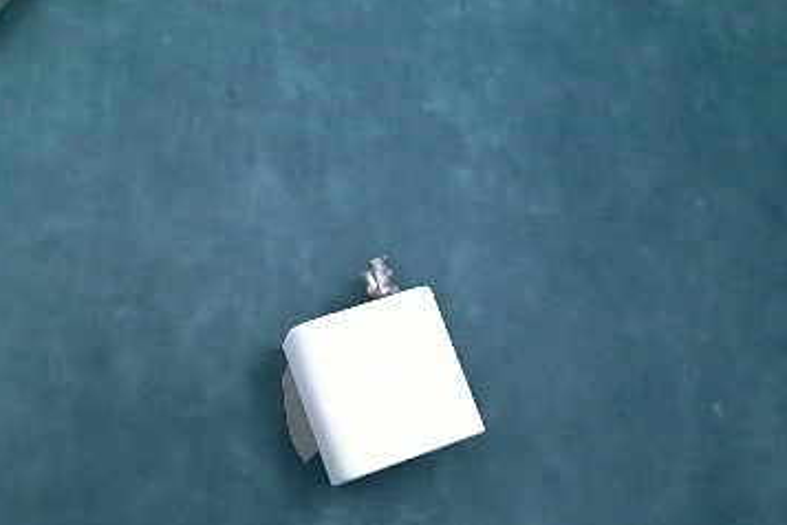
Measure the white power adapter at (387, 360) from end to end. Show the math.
Actual span ≈ 6.0 cm
Edges: (284, 401), (449, 337)
Span in pixels = √((449 - 284)² + (401 - 337)²) = 177 px
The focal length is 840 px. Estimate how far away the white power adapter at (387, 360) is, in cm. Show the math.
Distance from the camera = focal length × actual span / span in pixels = 840 × 6.0 / 177 = 28.5 cm
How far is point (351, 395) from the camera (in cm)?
26.0
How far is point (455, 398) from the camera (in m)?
0.265
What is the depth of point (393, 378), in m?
0.263
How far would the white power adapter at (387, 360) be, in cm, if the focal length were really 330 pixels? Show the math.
Distance from the camera = focal length × actual span / span in pixels = 330 × 6.0 / 177 = 11.2 cm
